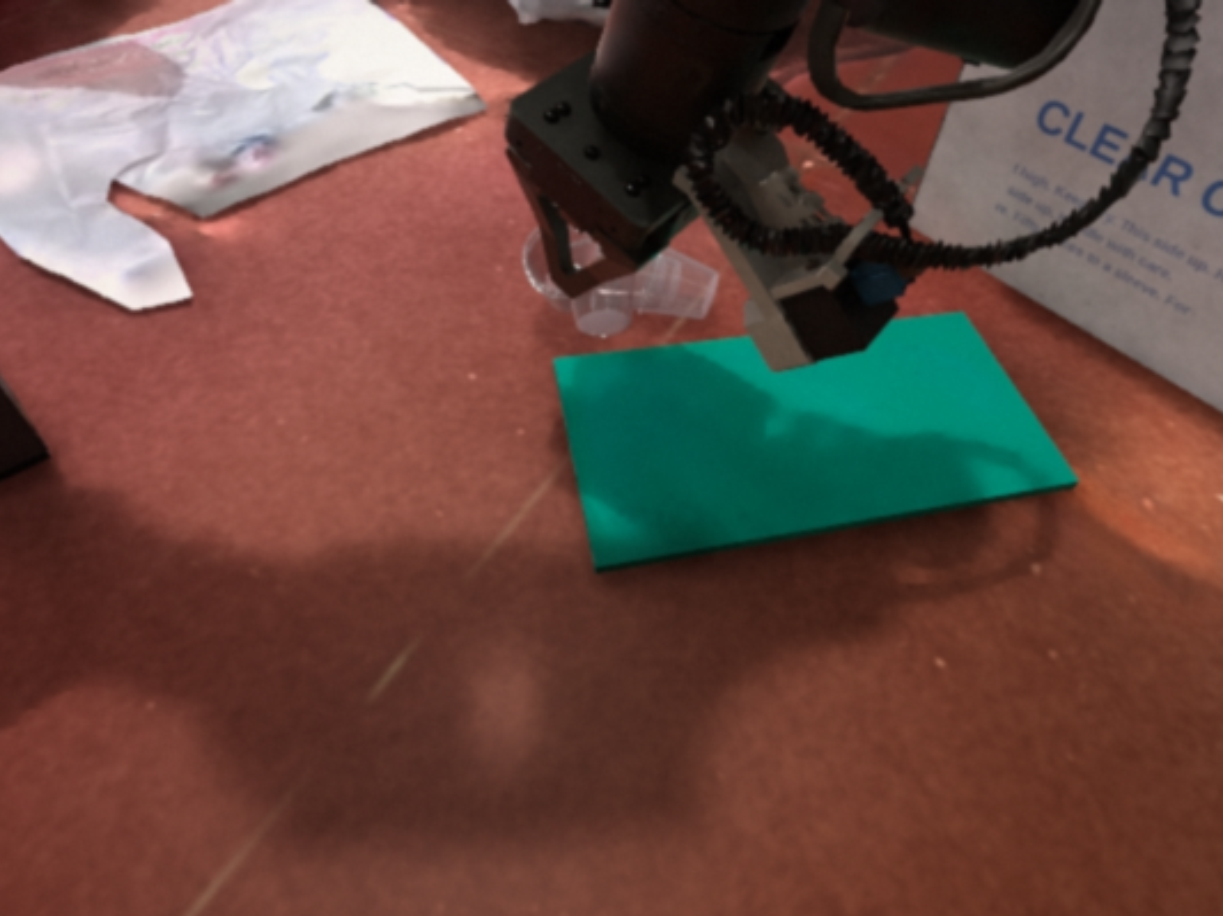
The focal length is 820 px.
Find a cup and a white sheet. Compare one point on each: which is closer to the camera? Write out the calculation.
Cup: pixel (687, 276), depth ~ 43.9 cm
White sheet: pixel (17, 159), depth ~ 51.2 cm
Depths: 43.9 < 51.2
Answer: cup
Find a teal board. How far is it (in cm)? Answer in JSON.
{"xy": [753, 444], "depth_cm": 40.0}
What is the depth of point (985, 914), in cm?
28.2
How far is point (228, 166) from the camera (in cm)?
51.9
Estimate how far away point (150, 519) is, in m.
0.363
